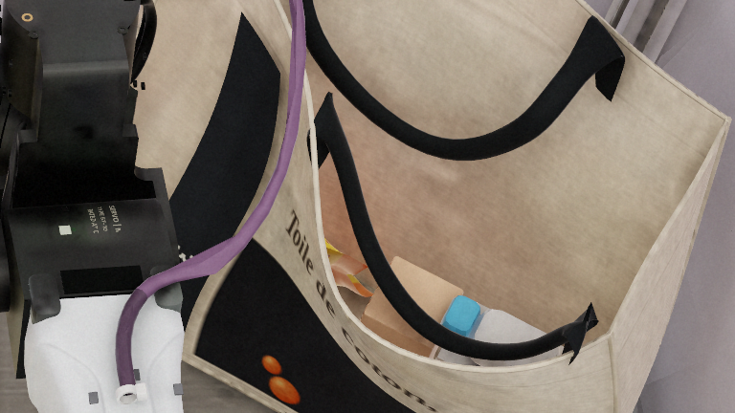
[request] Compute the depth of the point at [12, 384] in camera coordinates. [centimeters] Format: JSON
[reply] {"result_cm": 120.8}
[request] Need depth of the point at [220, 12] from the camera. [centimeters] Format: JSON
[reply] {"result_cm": 111.6}
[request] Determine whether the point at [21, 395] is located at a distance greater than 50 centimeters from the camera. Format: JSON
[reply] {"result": true}
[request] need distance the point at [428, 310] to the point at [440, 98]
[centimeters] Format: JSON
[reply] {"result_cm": 11.6}
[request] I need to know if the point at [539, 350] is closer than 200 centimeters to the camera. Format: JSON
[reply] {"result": true}
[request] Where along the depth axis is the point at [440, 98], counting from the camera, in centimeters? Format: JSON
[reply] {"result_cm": 116.8}
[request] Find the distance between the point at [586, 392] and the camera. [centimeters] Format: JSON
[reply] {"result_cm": 105.6}
